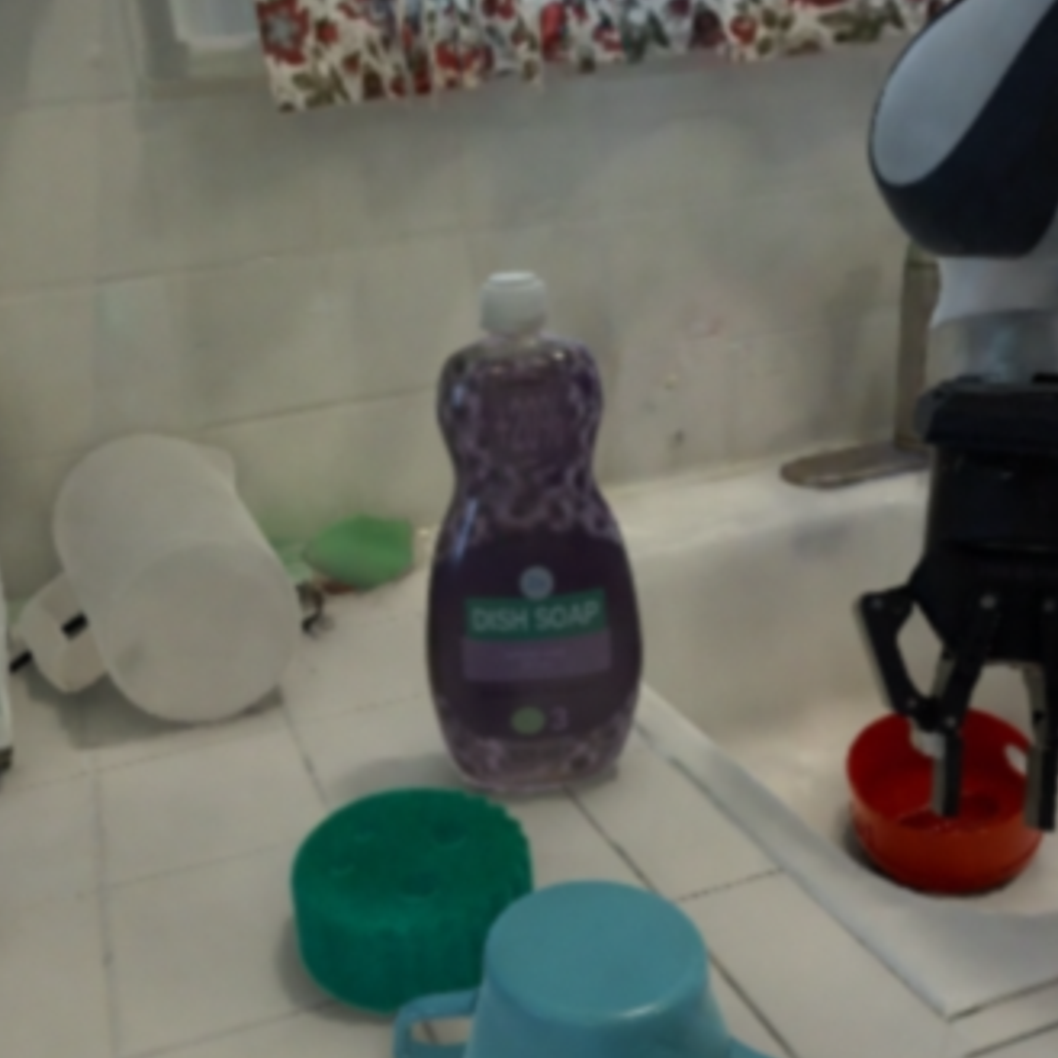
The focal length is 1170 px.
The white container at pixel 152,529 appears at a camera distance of 65 cm.
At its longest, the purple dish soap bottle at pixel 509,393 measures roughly 22 cm.
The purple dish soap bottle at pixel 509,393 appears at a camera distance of 49 cm.
